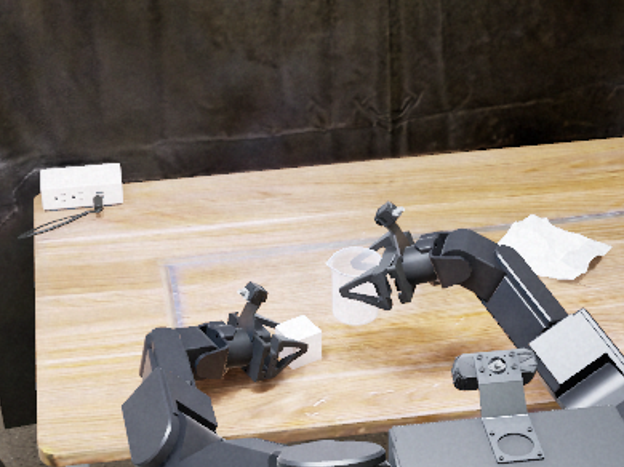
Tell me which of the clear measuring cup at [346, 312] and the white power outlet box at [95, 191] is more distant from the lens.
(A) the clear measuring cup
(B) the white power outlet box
(B)

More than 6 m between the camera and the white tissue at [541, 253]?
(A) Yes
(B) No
(B)

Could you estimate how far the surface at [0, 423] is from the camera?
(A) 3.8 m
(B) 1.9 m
(A)

